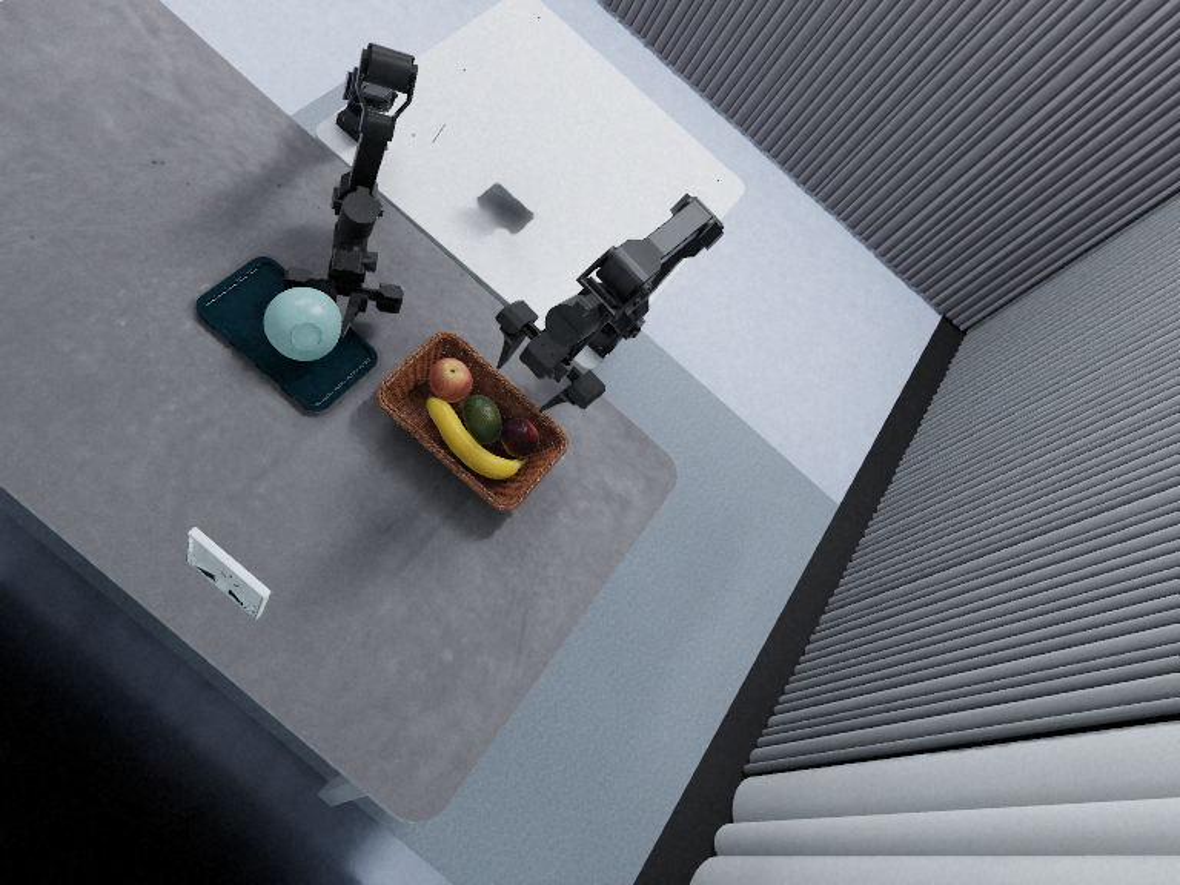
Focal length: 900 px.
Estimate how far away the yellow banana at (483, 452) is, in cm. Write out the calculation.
True span ≈ 16.7 cm
Opposite edges: (431, 417), (514, 473)
Span in pixels = √((514 - 431)² + (473 - 417)²) = 100 px
Distance = focal length · true span / span in pixels = 900 · 16.7 / 100 = 150.3 cm
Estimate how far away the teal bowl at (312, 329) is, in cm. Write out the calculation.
True span ≈ 11.7 cm
Opposite edges: (264, 324), (342, 324)
Span in pixels = 342 - 264 = 78 px
Distance = focal length · true span / span in pixels = 900 · 11.7 / 78 = 135.0 cm
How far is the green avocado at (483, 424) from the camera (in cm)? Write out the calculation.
True span ≈ 8.7 cm
Opposite edges: (474, 395), (490, 443)
Span in pixels = √((490 - 474)² + (443 - 395)²) = 51 px
Distance = focal length · true span / span in pixels = 900 · 8.7 / 51 = 153.5 cm
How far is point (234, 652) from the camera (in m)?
1.268
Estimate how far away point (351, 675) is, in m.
1.319
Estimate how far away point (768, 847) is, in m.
2.020
